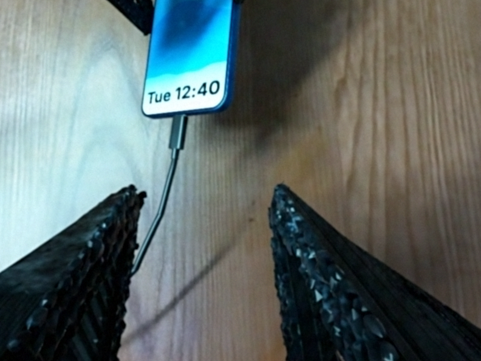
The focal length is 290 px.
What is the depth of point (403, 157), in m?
0.26
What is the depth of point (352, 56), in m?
0.28
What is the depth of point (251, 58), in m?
0.28
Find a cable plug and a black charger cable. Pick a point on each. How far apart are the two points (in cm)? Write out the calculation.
Cable plug: at (175, 132), depth ≈ 18.6 cm
Black charger cable: at (153, 231), depth ≈ 17.5 cm
Offset across the image ≈ 6.2 cm
Depth offset = 18.6 - 17.5 = 1.1 cm
Straight-line distance = √(offset across the image² + depth offset²) = √(6.2² + 1.1²) = 6.3 cm
